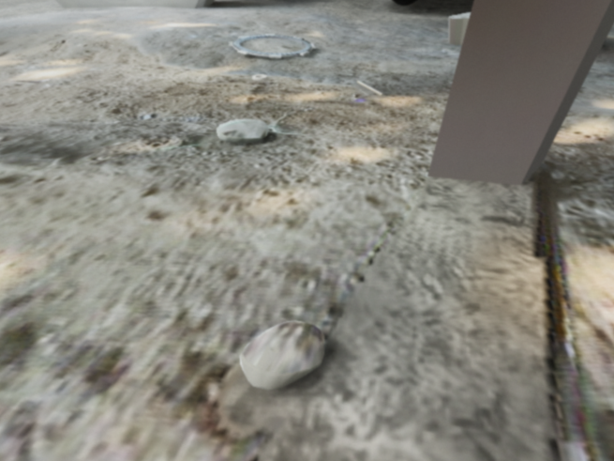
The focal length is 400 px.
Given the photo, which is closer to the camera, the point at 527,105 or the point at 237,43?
the point at 527,105

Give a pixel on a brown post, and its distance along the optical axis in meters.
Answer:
(486,126), 0.226 meters

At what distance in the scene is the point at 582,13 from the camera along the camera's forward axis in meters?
0.179

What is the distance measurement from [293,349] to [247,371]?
1.7cm

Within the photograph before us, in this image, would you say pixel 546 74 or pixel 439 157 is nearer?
pixel 546 74

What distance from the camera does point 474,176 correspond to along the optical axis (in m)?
0.250

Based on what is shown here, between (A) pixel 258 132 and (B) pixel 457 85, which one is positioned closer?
(B) pixel 457 85

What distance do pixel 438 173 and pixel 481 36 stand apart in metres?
0.084

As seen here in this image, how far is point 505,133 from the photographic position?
22.6cm

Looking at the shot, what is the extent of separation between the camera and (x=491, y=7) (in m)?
0.187

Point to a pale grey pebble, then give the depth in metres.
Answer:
(305, 345), 0.137 metres

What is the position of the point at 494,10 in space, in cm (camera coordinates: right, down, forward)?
(8.8, -10.2, 18.7)

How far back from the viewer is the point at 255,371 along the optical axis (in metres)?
0.131

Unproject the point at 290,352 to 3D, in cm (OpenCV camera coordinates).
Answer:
(-0.6, 4.1, 13.3)

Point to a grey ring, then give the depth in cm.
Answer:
(247, 52), 55.1 cm

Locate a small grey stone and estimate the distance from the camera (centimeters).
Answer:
[248, 126], 31.5 centimeters

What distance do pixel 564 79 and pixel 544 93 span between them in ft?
0.035

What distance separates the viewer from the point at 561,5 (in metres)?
0.179

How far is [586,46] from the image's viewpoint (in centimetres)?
18.7

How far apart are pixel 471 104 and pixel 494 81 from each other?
1.6 centimetres

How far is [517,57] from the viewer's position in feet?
0.649
